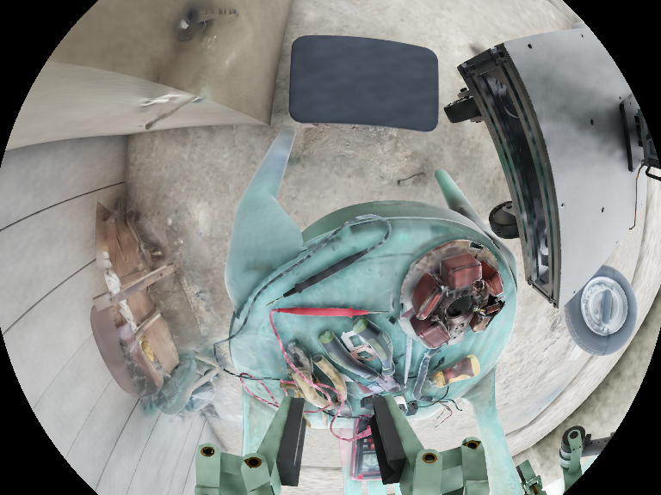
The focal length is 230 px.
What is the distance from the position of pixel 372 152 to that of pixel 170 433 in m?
1.555

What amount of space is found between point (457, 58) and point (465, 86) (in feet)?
0.307

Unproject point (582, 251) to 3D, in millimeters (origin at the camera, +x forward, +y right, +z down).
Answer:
(275, 509, 8)

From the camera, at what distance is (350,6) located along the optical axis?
0.398 meters

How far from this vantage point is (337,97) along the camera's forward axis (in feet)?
1.449

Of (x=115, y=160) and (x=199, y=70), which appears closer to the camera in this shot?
(x=199, y=70)

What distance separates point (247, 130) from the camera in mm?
544

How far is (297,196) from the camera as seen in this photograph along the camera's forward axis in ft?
2.034

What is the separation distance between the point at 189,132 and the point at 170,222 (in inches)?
10.93

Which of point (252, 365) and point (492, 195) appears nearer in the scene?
point (252, 365)

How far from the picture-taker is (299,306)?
0.225 m

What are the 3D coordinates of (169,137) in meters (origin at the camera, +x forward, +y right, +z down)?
(0.525, -0.474, -0.324)

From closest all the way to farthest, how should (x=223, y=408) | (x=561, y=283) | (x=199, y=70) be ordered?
(x=199, y=70)
(x=561, y=283)
(x=223, y=408)

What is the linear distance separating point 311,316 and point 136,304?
0.765 meters

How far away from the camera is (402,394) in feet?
0.961

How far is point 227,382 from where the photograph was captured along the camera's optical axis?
3.186 ft

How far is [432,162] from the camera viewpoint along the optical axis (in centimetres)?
58.6
